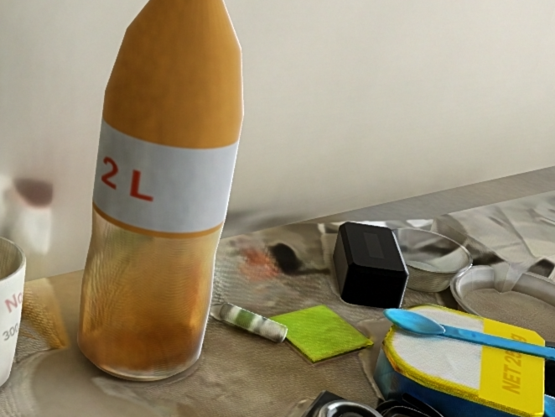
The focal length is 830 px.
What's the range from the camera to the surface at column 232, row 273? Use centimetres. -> Roughly 86.8 centimetres from the viewpoint.
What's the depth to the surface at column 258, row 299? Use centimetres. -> 82.6 centimetres, roughly.
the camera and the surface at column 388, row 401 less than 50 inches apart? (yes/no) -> Yes.
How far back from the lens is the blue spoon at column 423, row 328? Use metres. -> About 0.735 metres from the camera.
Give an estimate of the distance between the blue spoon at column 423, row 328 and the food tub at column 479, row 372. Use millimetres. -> My estimate is 65 millimetres.
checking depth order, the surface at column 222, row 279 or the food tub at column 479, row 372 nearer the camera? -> The food tub at column 479, row 372 is closer to the camera.
